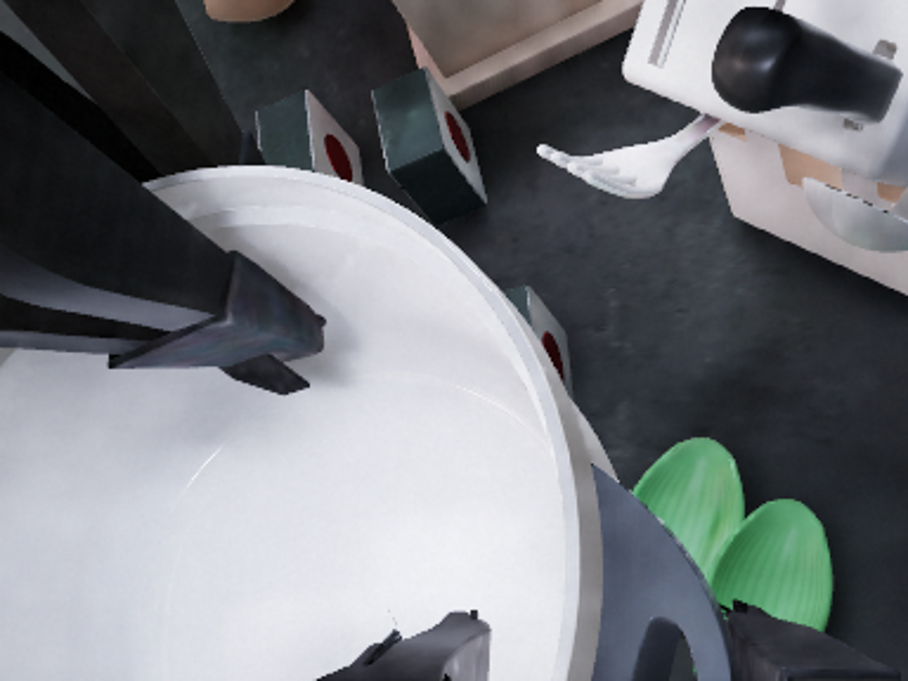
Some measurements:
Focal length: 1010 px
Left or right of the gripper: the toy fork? Right
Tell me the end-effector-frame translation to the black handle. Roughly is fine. Right: 3 centimetres, then up: 6 centimetres, then forward: 6 centimetres
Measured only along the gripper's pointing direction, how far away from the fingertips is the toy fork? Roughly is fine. 15 centimetres
